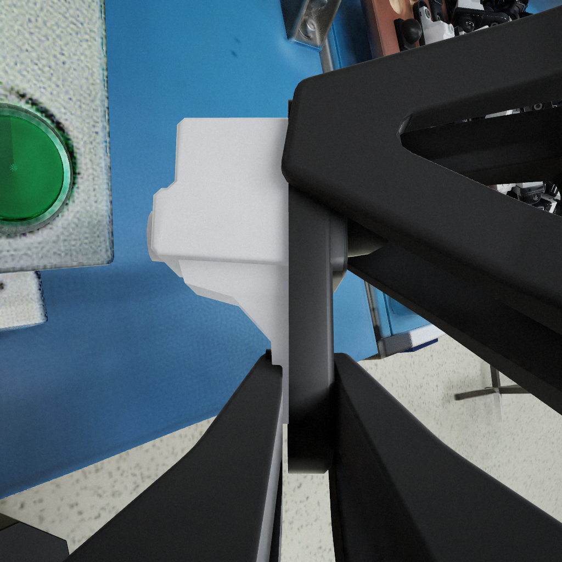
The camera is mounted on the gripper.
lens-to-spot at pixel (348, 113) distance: 2.7 inches
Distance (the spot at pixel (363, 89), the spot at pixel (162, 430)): 9.1 inches
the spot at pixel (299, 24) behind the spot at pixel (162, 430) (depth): 4.8 inches
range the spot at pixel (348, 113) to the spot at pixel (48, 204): 3.2 inches
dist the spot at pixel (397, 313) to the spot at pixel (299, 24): 9.4 inches
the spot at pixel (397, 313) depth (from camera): 17.1 inches
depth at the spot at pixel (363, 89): 2.7 inches
